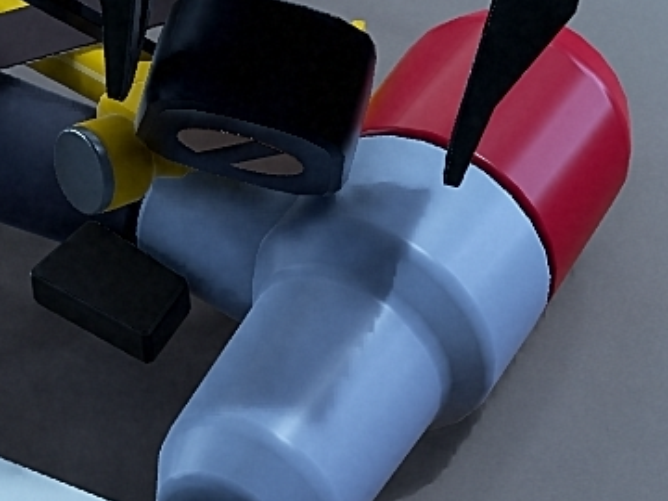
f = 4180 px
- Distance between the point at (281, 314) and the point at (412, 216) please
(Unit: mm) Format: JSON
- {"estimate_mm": 47}
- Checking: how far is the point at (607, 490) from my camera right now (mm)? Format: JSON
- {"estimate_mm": 1187}
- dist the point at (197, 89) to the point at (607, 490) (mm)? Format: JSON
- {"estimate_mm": 176}
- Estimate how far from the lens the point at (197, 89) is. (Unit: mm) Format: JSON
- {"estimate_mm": 1112}
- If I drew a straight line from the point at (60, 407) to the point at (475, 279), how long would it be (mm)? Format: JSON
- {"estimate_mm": 140}
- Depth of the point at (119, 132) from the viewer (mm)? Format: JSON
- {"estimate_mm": 1175}
